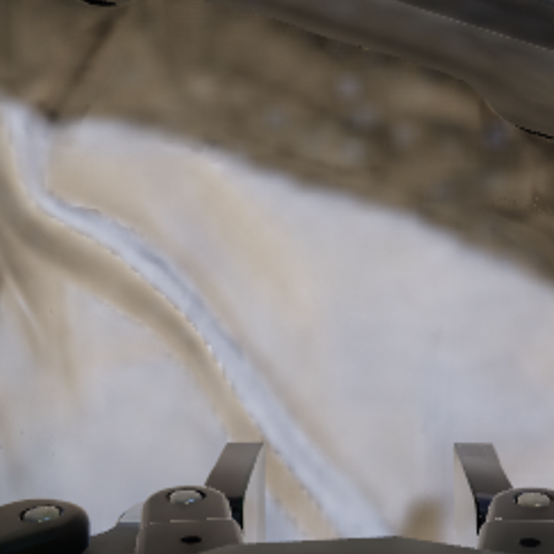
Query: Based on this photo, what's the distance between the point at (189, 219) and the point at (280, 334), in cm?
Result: Estimated: 3 centimetres.
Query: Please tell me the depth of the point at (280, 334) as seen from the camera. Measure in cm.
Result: Estimated at 21 centimetres.
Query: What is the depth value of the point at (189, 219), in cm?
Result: Roughly 20 centimetres from the viewpoint.
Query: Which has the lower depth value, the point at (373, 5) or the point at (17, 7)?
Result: That's the point at (373, 5).
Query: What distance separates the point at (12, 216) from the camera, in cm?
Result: 22 centimetres, roughly.
